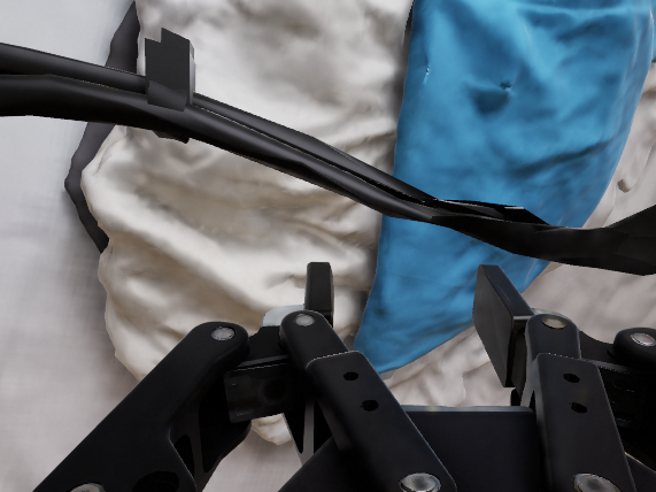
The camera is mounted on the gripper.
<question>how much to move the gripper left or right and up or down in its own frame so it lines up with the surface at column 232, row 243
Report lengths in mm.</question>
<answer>Move 81 mm left and 33 mm down.</answer>
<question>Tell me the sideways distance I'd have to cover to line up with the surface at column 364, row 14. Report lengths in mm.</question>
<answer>Something like 5 mm left.</answer>
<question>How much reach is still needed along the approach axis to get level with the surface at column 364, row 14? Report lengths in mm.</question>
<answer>122 mm forward.</answer>
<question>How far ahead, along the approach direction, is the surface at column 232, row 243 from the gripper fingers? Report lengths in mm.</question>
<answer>128 mm or so.</answer>
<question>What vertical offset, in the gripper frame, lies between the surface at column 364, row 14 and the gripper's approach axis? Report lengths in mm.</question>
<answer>That's 93 mm up, gripper frame.</answer>
